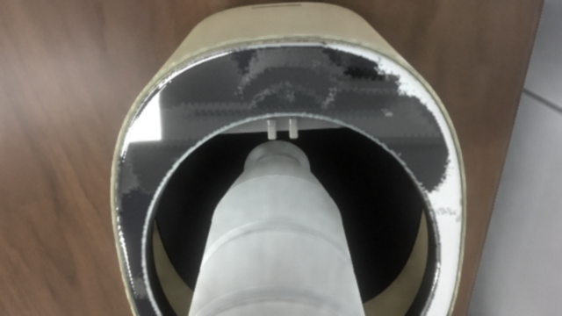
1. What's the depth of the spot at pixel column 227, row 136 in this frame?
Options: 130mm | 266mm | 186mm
266mm
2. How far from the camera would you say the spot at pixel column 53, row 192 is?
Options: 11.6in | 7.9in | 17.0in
11.6in
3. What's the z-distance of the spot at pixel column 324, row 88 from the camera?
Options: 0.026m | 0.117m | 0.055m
0.117m
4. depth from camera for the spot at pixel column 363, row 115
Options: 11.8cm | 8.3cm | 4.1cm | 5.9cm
11.8cm
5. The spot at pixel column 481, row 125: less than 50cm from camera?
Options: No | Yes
Yes
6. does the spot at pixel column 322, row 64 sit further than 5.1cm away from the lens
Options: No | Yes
Yes
